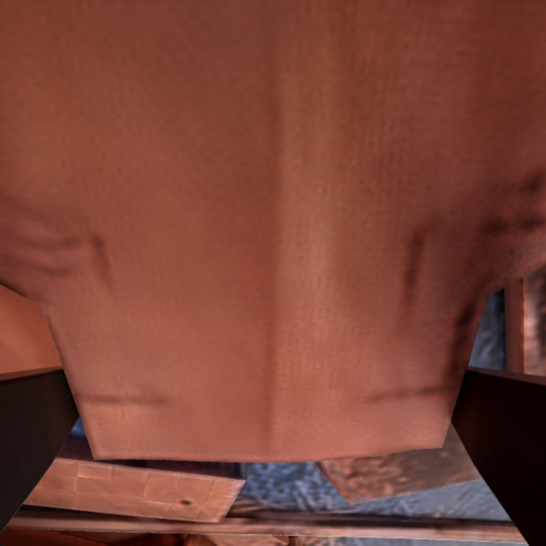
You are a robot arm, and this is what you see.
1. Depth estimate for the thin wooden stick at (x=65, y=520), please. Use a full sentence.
Along the camera's viewing axis, the thin wooden stick at (x=65, y=520) is 6.8in out.
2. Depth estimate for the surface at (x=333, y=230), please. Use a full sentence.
Along the camera's viewing axis, the surface at (x=333, y=230) is 2.7in out.
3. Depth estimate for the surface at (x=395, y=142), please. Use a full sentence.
Along the camera's viewing axis, the surface at (x=395, y=142) is 2.4in out.
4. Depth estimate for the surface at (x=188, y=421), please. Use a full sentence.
Along the camera's viewing axis, the surface at (x=188, y=421) is 3.5in out.
